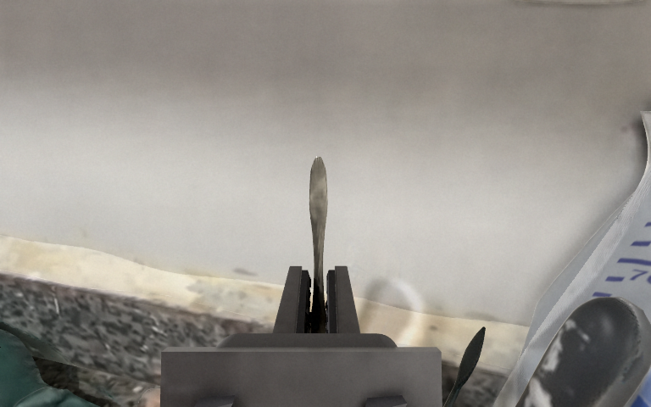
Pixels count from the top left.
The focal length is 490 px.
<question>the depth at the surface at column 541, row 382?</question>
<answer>0.157 meters</answer>
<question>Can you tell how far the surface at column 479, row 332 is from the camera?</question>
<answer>0.185 meters</answer>
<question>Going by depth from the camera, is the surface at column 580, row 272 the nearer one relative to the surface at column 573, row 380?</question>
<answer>no</answer>
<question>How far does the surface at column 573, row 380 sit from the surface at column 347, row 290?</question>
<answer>0.073 meters</answer>
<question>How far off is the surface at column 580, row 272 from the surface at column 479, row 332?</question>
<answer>0.086 meters</answer>
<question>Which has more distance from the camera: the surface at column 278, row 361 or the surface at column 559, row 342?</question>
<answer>the surface at column 559, row 342</answer>
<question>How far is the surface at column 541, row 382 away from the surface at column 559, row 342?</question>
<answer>0.014 meters</answer>
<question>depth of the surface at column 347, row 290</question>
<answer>0.144 meters</answer>
